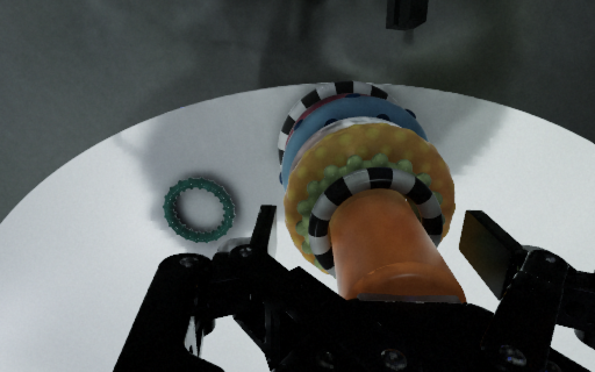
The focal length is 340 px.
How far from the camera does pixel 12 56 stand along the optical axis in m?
1.214

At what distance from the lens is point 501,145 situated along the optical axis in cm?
27.7

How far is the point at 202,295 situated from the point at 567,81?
1.536 meters

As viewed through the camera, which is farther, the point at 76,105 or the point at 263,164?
the point at 76,105

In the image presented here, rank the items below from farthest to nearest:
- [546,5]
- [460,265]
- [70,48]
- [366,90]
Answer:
[70,48] → [546,5] → [460,265] → [366,90]

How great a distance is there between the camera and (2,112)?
1289mm

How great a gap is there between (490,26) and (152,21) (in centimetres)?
115.0

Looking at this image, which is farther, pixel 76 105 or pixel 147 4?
pixel 76 105

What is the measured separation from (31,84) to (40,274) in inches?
49.38

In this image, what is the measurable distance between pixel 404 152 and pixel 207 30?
3.923ft

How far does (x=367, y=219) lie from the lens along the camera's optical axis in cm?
12.8

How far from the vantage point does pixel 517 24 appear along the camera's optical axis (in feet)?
3.755

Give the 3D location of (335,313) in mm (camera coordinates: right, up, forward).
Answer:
(9, -31, 82)

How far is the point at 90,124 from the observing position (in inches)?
51.19

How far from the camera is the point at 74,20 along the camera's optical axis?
3.825ft

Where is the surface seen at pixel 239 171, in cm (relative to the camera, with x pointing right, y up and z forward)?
(-4.9, 1.2, 28.9)

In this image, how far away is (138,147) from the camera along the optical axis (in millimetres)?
283

